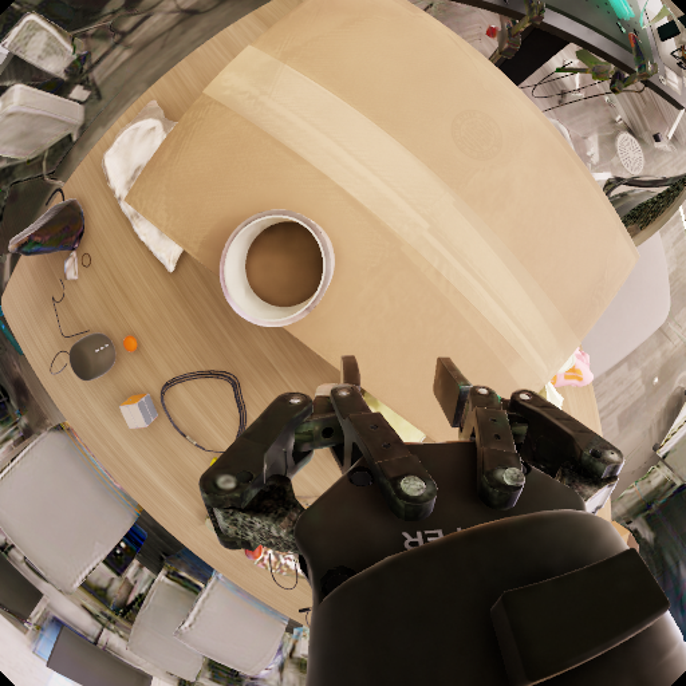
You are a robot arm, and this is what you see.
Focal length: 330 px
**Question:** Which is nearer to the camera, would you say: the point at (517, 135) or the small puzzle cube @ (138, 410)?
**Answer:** The point at (517, 135) is nearer.

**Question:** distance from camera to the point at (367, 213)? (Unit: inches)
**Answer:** I'd say 10.5 inches.

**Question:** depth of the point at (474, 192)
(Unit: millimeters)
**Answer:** That's 257 millimeters.

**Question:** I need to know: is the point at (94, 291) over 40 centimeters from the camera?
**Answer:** yes

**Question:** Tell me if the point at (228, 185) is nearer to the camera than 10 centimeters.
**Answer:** no

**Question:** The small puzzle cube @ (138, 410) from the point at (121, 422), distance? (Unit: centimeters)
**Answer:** I'd say 14.6 centimeters.

